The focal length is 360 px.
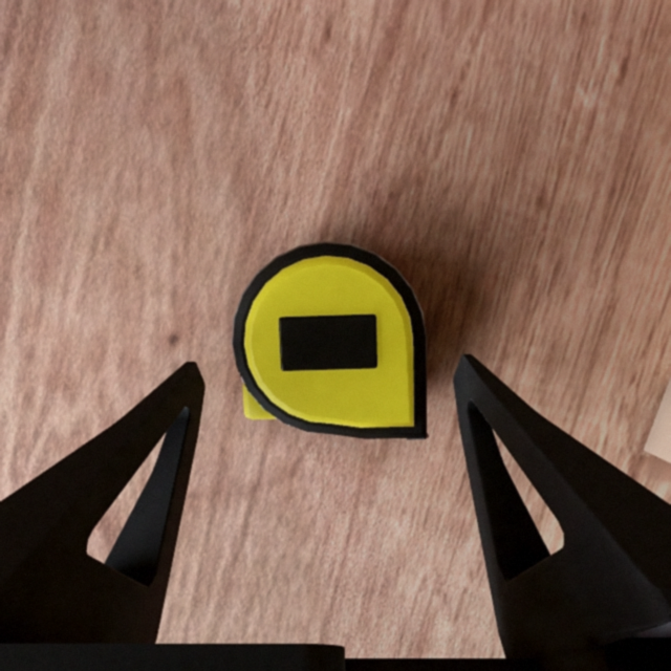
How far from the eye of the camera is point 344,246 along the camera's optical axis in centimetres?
11.9

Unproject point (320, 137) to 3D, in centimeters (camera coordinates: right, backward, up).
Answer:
(-0.6, -14.6, 8.1)

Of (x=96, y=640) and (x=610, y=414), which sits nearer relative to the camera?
(x=96, y=640)

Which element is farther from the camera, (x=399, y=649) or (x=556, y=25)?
(x=399, y=649)

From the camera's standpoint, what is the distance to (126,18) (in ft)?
0.466

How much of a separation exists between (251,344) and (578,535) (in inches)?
3.76

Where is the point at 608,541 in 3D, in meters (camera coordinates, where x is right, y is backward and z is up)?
(0.045, -0.058, -0.034)

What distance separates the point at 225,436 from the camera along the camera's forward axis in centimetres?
15.9

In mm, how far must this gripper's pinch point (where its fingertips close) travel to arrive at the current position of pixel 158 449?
93

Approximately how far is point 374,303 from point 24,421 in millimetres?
164

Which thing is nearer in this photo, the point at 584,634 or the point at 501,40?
the point at 584,634

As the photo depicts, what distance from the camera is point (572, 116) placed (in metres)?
0.145

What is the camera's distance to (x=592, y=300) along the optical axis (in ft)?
0.499

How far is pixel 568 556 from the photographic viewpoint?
2.69 inches

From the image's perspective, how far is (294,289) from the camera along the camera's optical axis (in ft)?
0.382

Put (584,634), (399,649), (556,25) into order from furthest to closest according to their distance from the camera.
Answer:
1. (399,649)
2. (556,25)
3. (584,634)

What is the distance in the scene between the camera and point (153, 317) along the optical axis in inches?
6.06

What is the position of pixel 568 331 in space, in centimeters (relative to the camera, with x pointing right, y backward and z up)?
(10.0, -15.3, 0.2)

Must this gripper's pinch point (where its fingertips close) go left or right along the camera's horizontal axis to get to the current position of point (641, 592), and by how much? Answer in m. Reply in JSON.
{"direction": "right", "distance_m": 0.048}

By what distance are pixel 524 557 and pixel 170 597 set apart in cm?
15.8

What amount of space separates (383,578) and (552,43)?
0.238 m

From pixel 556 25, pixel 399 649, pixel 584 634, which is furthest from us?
pixel 399 649

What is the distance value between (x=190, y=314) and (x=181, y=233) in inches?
1.34

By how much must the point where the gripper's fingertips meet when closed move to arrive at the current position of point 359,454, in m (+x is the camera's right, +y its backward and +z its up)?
(0.013, -0.035, -0.041)

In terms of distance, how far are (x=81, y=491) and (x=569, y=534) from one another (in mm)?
94

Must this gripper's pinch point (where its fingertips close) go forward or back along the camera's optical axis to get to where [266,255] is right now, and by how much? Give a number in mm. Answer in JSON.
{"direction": "forward", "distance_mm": 27}

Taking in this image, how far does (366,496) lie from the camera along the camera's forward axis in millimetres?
161
